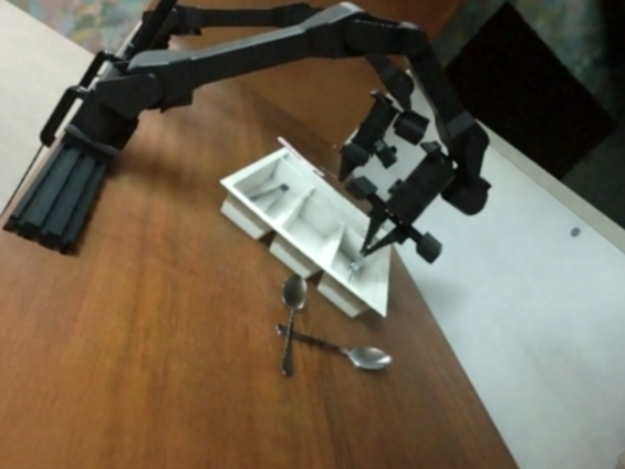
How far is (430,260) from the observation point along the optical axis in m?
0.77

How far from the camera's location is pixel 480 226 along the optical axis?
3.606 ft

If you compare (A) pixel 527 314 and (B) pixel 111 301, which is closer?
(B) pixel 111 301

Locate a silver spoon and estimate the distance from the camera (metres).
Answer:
(294, 288), 0.737 metres

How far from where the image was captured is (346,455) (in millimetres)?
550

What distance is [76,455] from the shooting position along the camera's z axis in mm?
364

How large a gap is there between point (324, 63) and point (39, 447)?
1528mm

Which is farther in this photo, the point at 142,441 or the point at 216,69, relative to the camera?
the point at 216,69

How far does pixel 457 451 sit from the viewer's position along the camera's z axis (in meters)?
0.71

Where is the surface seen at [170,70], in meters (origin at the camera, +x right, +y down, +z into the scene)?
(-0.169, -0.197, 0.583)

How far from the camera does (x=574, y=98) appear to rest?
1.11 meters

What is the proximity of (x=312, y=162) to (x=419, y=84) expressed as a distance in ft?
2.53

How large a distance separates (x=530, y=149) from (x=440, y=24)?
718 millimetres

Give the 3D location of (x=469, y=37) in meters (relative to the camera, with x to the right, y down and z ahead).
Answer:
(0.527, -0.663, 1.593)

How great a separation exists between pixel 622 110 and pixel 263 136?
2.764ft

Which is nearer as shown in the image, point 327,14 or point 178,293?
point 178,293

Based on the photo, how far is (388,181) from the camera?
1488mm

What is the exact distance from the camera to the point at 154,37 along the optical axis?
808mm
